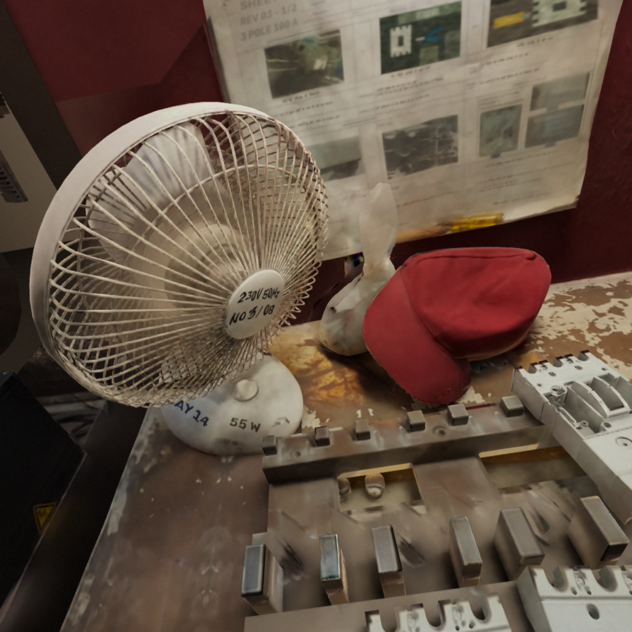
The red cap at pixel x=500, y=300 and the spot at x=247, y=522: distance?
(A) 37 cm
(B) 11 cm
(C) 20 cm
=> A
Of the red cap at pixel x=500, y=300 and the spot at x=466, y=498, which sits deeper in the scene?
(A) the spot at x=466, y=498
(B) the red cap at pixel x=500, y=300
=> B
How much more distant from the viewpoint is the spot at x=247, y=522 than the spot at x=97, y=151?
(A) 34 cm
(B) 72 cm
(C) 7 cm
(D) 16 cm
=> D
Give the 3D distance separating the spot at x=97, y=151 and the spot at x=466, y=498.
(A) 79 cm
(B) 37 cm
=> B
In this picture, how far from the camera is the spot at x=540, y=502?
(A) 29 cm
(B) 10 cm
(C) 14 cm
(D) 20 cm
=> A
From this vantage point, how far off is the spot at x=186, y=586?
(A) 16 cm
(B) 4 cm
(C) 32 cm
(D) 8 cm
=> C
Range to the spot at x=422, y=363?
(A) 42 cm
(B) 23 cm
(C) 13 cm
=> A
